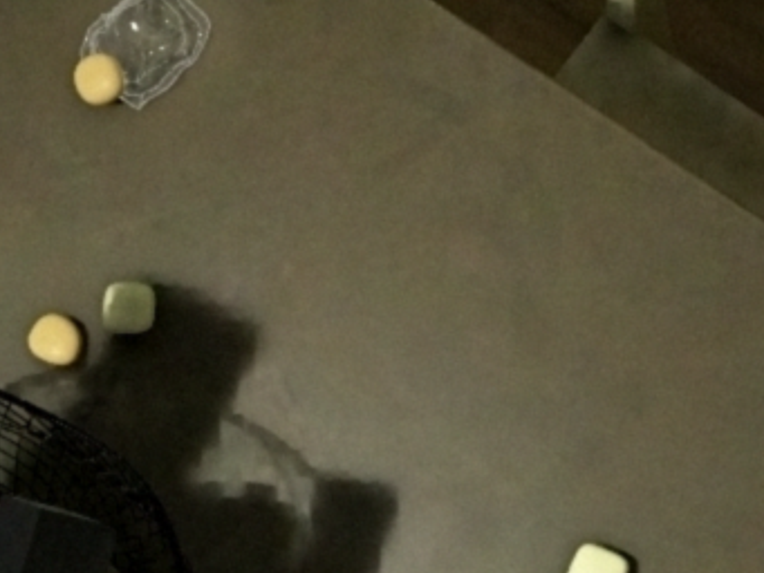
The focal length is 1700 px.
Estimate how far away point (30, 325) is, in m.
0.768
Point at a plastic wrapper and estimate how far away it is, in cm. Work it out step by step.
Position in the image: (140, 43)
Opposite edges: (114, 6), (181, 73)
Span in pixels = √((181 - 114)² + (73 - 6)²) = 95 px
Real span ≈ 4.3 cm
Distance from the camera = focal length · real span / span in pixels = 1700 · 4.3 / 95 = 76.9 cm
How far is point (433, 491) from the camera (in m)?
0.732
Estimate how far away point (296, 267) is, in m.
0.755
